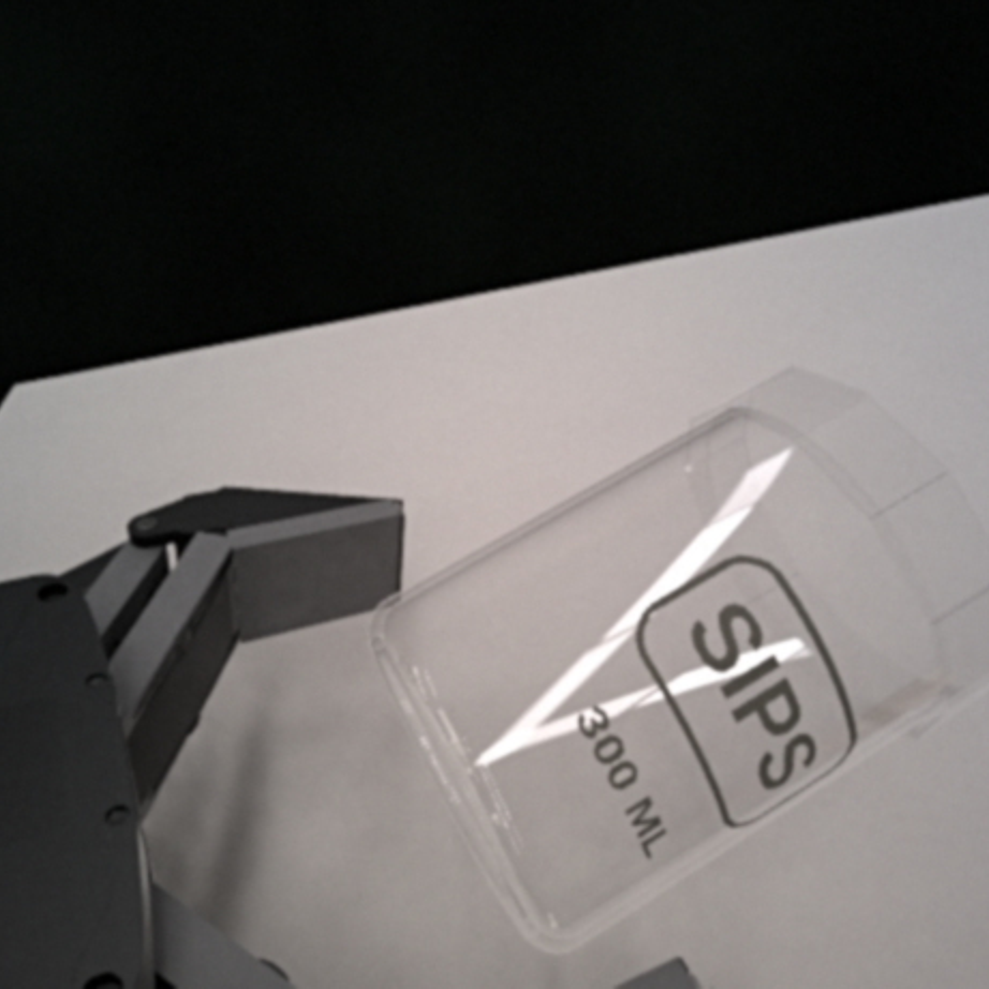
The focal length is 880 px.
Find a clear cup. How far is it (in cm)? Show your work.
Location: (824, 612)
Edge pixels: (442, 797), (960, 488)
Span in pixels = √((960 - 442)² + (797 - 488)²) = 603 px
True span ≈ 9.8 cm
Depth = focal length · true span / span in pixels = 880 · 9.8 / 603 = 14.3 cm
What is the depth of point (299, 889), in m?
0.197
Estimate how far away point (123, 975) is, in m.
0.098
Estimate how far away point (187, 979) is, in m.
0.110
